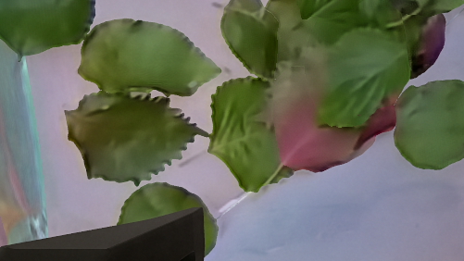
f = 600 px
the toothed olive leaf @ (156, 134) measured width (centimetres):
6.1
